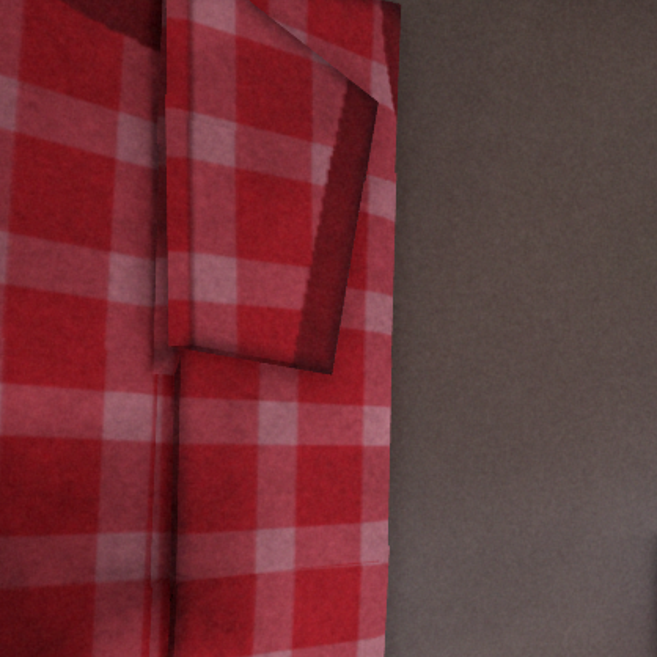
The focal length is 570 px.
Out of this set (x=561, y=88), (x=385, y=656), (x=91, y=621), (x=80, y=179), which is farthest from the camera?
(x=561, y=88)

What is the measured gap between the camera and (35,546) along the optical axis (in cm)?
14.2

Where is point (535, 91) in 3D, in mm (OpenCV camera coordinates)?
(88, -98, 276)

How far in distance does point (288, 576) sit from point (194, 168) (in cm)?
12.7

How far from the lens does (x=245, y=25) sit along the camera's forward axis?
0.190 metres

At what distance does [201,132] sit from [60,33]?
4.4 cm

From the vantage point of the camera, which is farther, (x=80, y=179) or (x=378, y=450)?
(x=378, y=450)

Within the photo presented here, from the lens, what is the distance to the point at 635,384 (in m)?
0.291

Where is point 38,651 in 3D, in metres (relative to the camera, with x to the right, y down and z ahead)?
(-0.079, 0.087, 0.137)

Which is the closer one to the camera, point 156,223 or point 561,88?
point 156,223

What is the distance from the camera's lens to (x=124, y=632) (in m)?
0.149

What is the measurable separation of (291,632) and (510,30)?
256mm

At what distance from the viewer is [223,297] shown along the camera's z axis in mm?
172

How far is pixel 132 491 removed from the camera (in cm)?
15.7

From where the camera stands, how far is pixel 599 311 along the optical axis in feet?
0.927

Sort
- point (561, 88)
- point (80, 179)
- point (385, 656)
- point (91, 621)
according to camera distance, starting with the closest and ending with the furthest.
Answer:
point (91, 621)
point (80, 179)
point (385, 656)
point (561, 88)

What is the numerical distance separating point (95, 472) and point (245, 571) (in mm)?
55

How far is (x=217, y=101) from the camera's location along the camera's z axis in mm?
181

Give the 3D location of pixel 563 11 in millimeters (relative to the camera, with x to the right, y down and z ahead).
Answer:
(103, -136, 292)

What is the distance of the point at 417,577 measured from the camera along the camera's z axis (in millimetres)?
209

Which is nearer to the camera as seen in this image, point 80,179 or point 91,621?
point 91,621

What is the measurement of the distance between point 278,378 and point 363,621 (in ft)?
0.293
